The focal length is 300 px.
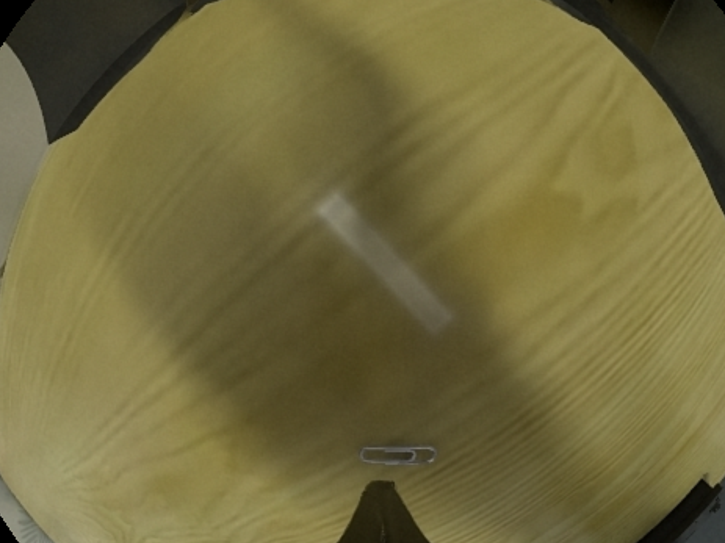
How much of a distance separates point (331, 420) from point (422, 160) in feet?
0.297

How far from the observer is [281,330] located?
0.307 feet

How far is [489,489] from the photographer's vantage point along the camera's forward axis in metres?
0.099

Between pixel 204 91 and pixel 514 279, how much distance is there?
124 mm

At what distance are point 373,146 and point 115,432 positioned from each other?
0.182 metres

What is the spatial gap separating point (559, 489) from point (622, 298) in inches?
3.83

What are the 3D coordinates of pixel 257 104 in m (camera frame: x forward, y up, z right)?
(0.085, 0.055, -0.035)

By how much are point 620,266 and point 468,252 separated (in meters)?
0.065

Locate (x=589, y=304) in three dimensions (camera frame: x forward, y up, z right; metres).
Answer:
(0.088, -0.011, 0.082)

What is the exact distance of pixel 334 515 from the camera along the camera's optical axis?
0.104 metres

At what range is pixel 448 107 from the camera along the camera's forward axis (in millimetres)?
83

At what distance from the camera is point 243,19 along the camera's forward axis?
0.081 meters

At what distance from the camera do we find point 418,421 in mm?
96

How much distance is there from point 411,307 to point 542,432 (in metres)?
0.078

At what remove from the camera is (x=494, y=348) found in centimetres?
9.1

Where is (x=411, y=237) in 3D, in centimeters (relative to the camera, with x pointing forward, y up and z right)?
(8.8, 1.0, 1.4)

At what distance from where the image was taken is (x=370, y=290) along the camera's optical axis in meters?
0.091

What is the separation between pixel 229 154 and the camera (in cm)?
8.8
